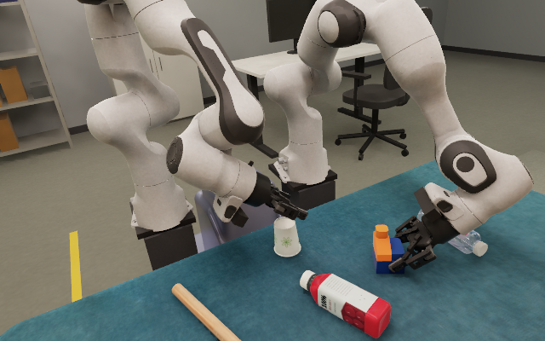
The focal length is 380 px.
The camera depth at the spot at pixel (152, 154) is 100 centimeters.
Between the orange toy block at (386, 252) and the red bottle at (356, 311), the nearer to the camera turns out to be the red bottle.
When the wooden stick at (195, 306) and the spot at pixel (273, 89) are compared by camera distance, the farther is the spot at pixel (273, 89).
The spot at pixel (186, 134) is at a depth of 73 centimeters.
The distance from the camera to the spot at pixel (310, 205) is 128 centimeters.
The distance from the red bottle at (356, 311) to the wooden stick at (195, 306) is 33 centimeters.
Relative to the camera, the spot at pixel (496, 205) sits at a depth of 75 centimeters.
